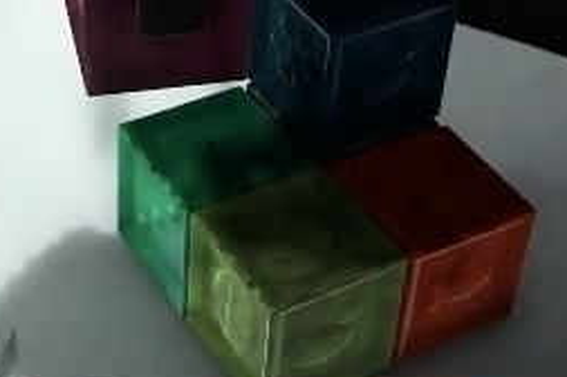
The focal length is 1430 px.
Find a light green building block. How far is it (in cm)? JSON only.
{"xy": [254, 301], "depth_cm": 47.6}
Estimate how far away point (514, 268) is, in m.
0.514
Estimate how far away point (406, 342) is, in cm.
51.1
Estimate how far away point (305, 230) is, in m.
0.488
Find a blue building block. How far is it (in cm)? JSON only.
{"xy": [359, 32], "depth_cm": 49.0}
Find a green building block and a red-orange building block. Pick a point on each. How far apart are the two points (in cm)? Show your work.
Green building block: pixel (243, 149), depth: about 52.3 cm
Red-orange building block: pixel (435, 223), depth: about 49.5 cm
Offset across the image: about 7.0 cm
Depth offset = 52.3 - 49.5 = 2.8 cm
Straight-line distance = sqrt(offset across the image^2 + depth offset^2) = sqrt(7.0^2 + 2.8^2) = 7.5 cm
